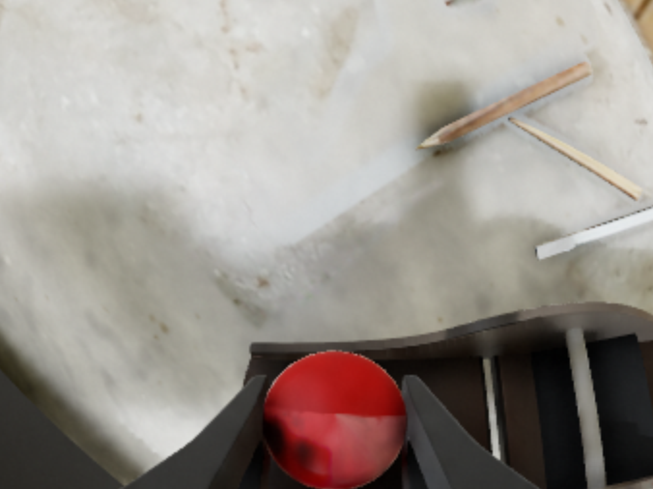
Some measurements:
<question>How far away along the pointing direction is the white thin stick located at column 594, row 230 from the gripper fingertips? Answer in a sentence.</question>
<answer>The forward offset of the white thin stick located at column 594, row 230 from the gripper's fingertips along the tool axis is 0.129m.</answer>
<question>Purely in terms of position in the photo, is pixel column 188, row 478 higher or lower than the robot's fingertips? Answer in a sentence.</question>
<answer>In the photo, pixel column 188, row 478 appears lower than the robot's fingertips.</answer>
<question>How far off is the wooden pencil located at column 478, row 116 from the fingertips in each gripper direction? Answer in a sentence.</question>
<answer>The move that takes the tool tip to the wooden pencil located at column 478, row 116, in its own frame, is 0.064m to the right, 0.036m up and 0.135m forward.</answer>
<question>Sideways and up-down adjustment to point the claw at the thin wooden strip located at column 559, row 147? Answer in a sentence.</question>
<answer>Along its own axes, the gripper should go toward the thin wooden strip located at column 559, row 147 by 0.108m to the right and 0.023m up.</answer>
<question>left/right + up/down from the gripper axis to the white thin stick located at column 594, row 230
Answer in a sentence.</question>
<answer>To center the white thin stick located at column 594, row 230 on the tool axis, the gripper moves 0.134m to the right and 0.018m down.</answer>
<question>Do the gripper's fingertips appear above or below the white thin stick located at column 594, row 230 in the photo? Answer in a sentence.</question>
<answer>The gripper's fingertips appear below the white thin stick located at column 594, row 230 in the photo.</answer>
